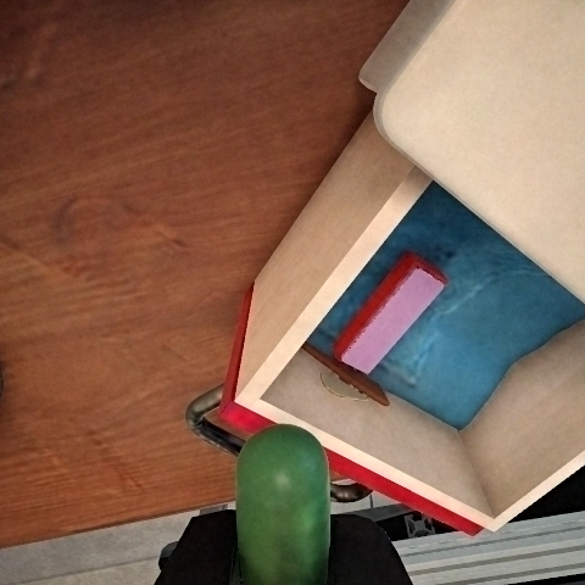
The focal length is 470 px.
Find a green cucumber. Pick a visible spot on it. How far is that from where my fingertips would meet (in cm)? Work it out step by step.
Where the fingertips would meet: at (286, 516), depth ≈ 11.2 cm
Green cucumber: at (276, 540), depth ≈ 8.4 cm
Forward = object depth - fingertip depth = 8.4 - 11.2 = -2.8 cm
Right of the fingertips ≈ -0.1 cm
Down from the fingertips ≈ -0.9 cm
Distance = √(forward² + right² + down²) = √((-2.8)² + (-0.1)² + (-0.9)²) = 2.9 cm
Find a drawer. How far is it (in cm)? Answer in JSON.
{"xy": [521, 438], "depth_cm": 17.9}
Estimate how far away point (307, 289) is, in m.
0.137
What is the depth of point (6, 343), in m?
0.238
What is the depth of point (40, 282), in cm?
22.2
